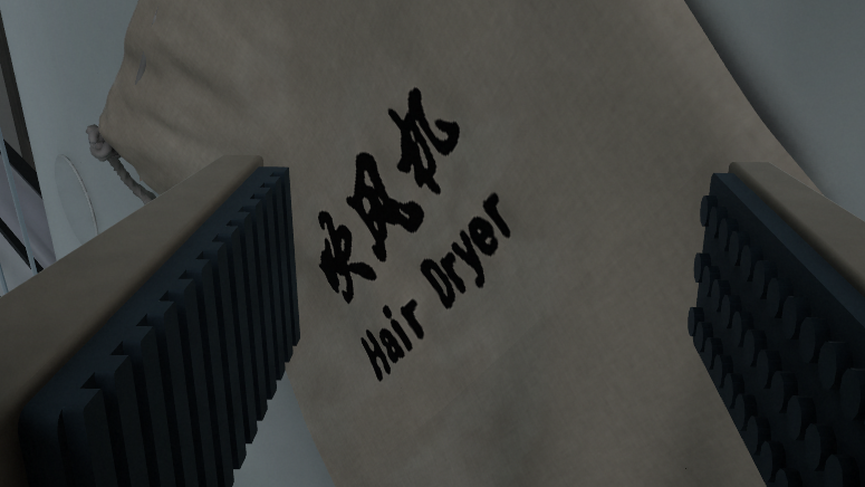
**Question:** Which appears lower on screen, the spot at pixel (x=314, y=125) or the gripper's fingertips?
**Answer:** the gripper's fingertips

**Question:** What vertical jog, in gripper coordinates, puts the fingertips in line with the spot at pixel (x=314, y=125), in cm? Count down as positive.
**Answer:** 2.7

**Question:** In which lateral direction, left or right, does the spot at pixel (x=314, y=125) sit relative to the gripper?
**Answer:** left

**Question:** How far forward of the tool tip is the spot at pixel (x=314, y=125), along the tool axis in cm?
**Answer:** 21.7

